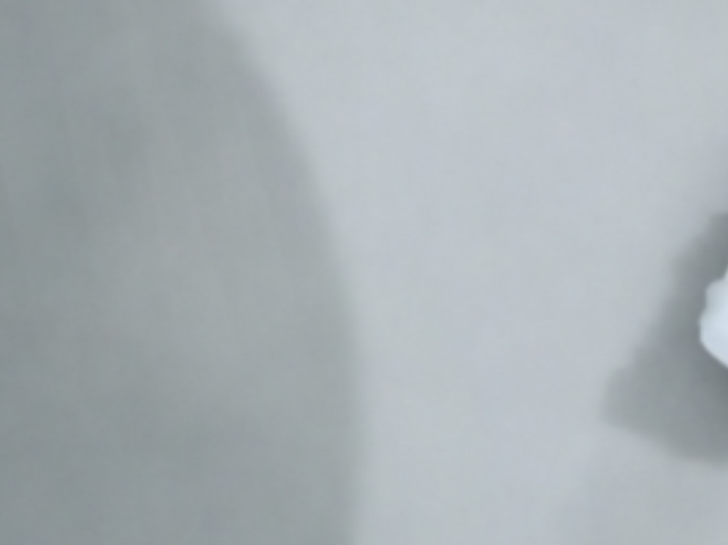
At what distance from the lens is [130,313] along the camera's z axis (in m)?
0.620

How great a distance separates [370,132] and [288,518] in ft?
0.137

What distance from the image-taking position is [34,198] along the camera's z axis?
2.057ft

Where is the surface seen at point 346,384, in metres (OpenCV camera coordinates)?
(-0.002, 0.010, 0.615)

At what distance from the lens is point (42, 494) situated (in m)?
0.611

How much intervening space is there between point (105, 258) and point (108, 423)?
0.018 m

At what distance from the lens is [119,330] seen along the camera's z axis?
2.031 feet

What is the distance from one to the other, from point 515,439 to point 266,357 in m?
0.025

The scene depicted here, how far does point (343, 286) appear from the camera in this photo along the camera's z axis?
0.620m

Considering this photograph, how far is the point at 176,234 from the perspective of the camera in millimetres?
624

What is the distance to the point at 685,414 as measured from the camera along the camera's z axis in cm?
61.1

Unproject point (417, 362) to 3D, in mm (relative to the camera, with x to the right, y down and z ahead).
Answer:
(5, 8, 616)

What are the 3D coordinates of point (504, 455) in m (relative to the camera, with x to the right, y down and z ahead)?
(0.013, 0.017, 0.610)

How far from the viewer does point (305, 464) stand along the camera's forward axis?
0.611 metres

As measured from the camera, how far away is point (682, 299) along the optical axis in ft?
2.026
